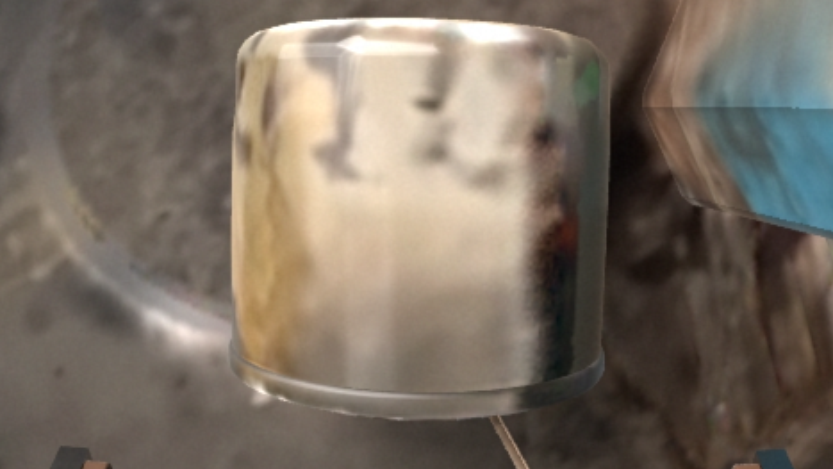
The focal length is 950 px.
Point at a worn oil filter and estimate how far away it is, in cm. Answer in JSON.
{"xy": [391, 175], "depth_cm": 13.5}
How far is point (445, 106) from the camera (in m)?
0.13
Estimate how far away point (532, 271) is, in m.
0.14
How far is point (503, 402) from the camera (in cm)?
13.8
